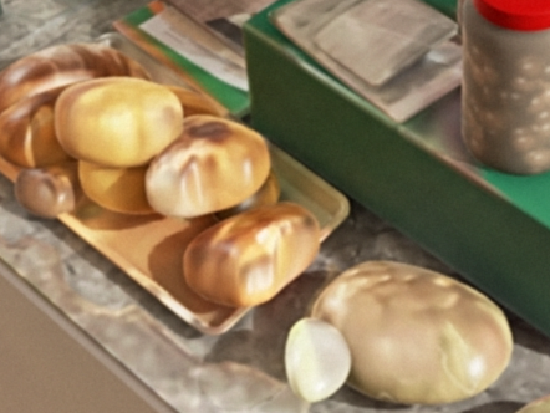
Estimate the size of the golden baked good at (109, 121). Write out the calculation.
True span ≈ 10.3 cm
Endpoints: (54, 121), (182, 121)
Span in the image = 182 - 54 = 128 px
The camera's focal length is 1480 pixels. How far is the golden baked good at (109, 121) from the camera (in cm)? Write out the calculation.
Depth = focal length × true span / span in the image = 1480 × 10.3 / 128 = 119.1 cm
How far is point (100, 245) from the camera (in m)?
1.180
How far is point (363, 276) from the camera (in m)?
1.110
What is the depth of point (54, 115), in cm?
121.1
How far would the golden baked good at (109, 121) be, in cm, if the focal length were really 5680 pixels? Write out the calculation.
Depth = focal length × true span / span in the image = 5680 × 10.3 / 128 = 457.1 cm
